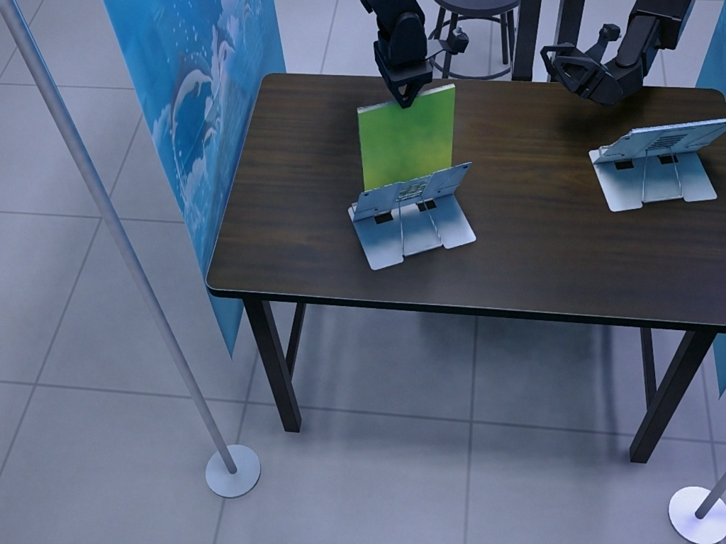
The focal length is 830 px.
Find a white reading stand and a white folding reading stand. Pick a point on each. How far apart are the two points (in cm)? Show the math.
White reading stand: at (382, 244), depth ≈ 156.3 cm
White folding reading stand: at (677, 180), depth ≈ 161.1 cm
Offset in the image plane ≈ 59.1 cm
Depth offset = 161.1 - 156.3 = 4.8 cm
Total distance = √(offset in the image plane² + depth offset²) = √(59.1² + 4.8²) = 59.3 cm
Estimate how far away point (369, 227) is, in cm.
158.9
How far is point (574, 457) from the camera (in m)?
2.070
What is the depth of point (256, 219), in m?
1.622
